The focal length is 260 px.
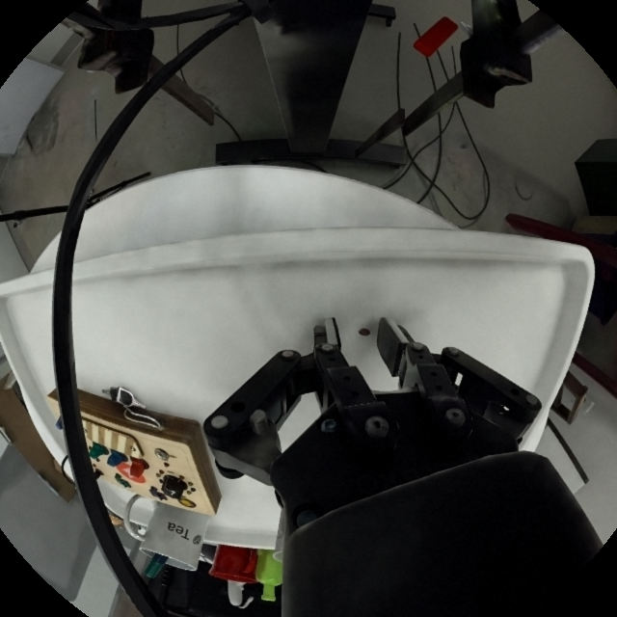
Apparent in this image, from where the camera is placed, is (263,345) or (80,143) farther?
(80,143)

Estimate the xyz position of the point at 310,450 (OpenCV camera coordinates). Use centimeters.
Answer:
(0.1, 4.1, 6.9)

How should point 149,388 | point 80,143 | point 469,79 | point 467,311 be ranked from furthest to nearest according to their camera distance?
point 80,143, point 149,388, point 467,311, point 469,79

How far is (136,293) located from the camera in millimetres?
164

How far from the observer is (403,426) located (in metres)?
0.08

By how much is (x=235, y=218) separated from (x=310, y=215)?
0.05 meters

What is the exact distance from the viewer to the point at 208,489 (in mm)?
215

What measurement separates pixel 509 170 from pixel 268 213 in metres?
1.15

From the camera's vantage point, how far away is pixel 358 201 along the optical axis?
149mm

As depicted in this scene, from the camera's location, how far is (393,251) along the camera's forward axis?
0.428ft

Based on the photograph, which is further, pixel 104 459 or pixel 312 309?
pixel 104 459

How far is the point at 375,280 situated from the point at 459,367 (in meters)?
0.08

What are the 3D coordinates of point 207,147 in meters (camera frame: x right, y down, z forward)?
(-0.350, -0.557, 0.742)

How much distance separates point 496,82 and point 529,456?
16.8 cm

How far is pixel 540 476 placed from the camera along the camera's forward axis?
2.6 cm

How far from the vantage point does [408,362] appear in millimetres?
114

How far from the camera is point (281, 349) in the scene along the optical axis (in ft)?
0.59
